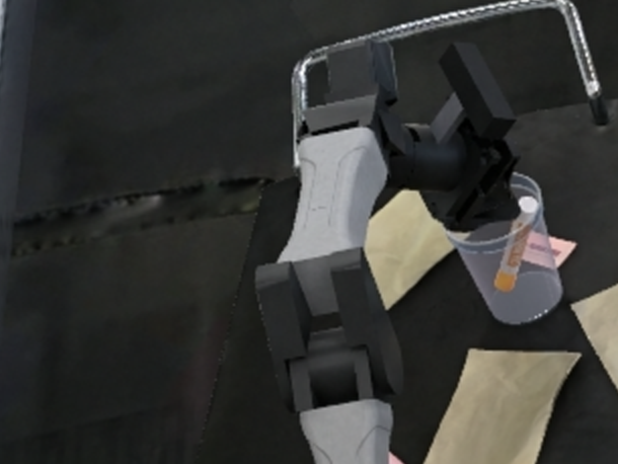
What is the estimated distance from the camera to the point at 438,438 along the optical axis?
446.4cm

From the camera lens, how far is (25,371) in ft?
20.652

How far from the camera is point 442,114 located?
4.368 meters

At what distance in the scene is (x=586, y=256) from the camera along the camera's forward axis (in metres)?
4.586

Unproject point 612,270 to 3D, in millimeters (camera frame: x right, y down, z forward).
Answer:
(272, 34, 4560)

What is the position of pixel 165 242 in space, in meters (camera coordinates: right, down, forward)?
(-0.181, 0.013, 6.399)

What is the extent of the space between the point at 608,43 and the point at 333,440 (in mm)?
2390

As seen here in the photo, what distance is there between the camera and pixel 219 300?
6.280m

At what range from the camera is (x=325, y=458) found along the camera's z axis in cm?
409.2

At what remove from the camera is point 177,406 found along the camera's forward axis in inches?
242.44

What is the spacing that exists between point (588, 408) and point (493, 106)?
0.296 meters

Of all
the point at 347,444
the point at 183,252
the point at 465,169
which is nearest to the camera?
the point at 347,444

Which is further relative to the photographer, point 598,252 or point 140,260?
point 140,260

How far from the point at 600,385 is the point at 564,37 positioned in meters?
2.041

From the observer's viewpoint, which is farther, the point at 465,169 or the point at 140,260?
the point at 140,260

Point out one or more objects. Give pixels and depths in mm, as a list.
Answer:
- beige napkin (495, 396): 4482 mm

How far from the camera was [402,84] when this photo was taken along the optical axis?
255.40 inches

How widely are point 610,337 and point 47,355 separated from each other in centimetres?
190.8
